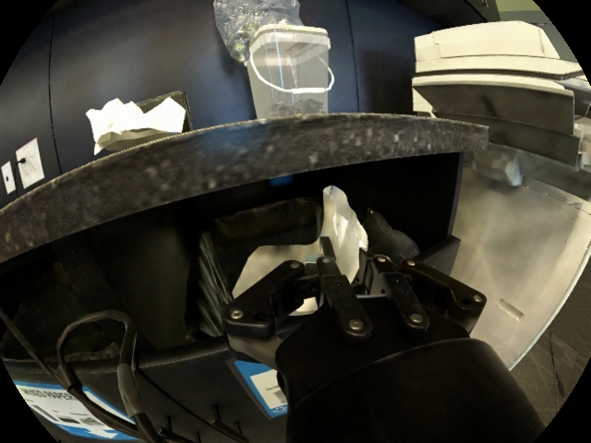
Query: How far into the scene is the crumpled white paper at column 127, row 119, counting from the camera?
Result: 6.9in.
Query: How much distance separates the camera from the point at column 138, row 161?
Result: 3.5in.
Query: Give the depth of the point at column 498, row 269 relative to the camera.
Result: 18.3in.
